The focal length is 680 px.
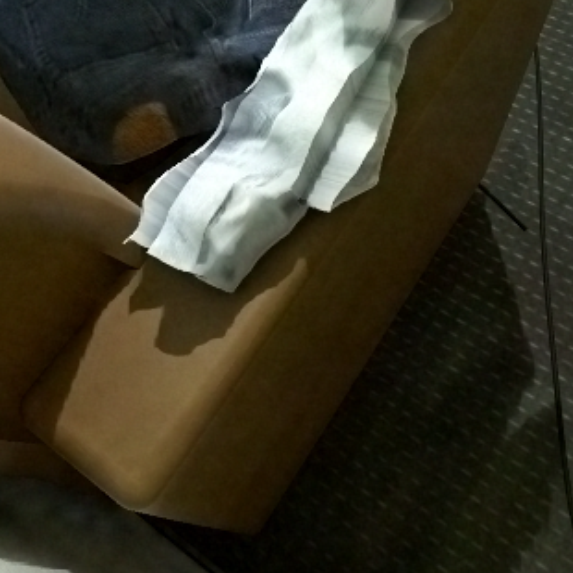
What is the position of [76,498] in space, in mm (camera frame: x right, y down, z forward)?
(-229, 227, 752)

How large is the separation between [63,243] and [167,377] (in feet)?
0.337

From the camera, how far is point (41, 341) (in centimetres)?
40.5

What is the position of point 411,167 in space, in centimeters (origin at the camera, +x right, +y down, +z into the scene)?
(10.1, -9.8, 55.6)

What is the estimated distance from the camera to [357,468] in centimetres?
106.6

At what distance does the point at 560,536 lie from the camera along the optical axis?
1.021 meters

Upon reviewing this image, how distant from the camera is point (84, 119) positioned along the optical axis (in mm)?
724

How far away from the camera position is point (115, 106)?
2.323 ft

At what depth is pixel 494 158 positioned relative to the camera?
1238mm

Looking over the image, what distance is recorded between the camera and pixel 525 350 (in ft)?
3.660

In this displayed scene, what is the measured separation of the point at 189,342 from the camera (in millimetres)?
420

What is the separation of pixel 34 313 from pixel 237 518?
1.398ft

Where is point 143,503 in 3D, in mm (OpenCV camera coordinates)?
(-83, 123, 399)

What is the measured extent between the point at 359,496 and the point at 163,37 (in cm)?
70.7

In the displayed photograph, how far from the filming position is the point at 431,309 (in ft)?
3.758
